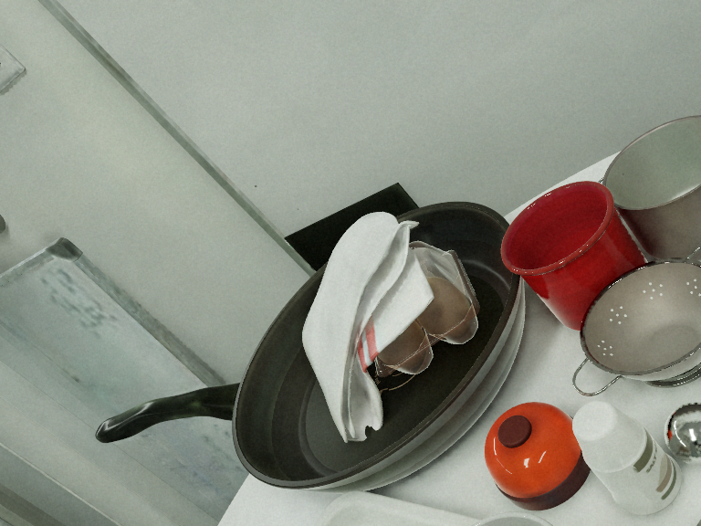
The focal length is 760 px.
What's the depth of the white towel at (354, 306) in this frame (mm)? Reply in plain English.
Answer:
The range from the camera to the white towel at (354, 306) is 623 mm.
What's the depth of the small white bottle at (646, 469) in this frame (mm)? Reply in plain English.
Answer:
The range from the camera to the small white bottle at (646, 469) is 425 mm.
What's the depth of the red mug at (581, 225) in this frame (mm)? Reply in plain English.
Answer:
The range from the camera to the red mug at (581, 225) is 598 mm.
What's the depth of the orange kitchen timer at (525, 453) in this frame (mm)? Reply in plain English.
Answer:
The range from the camera to the orange kitchen timer at (525, 453) is 481 mm.
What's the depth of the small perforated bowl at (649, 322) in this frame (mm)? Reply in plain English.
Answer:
The range from the camera to the small perforated bowl at (649, 322) is 528 mm.
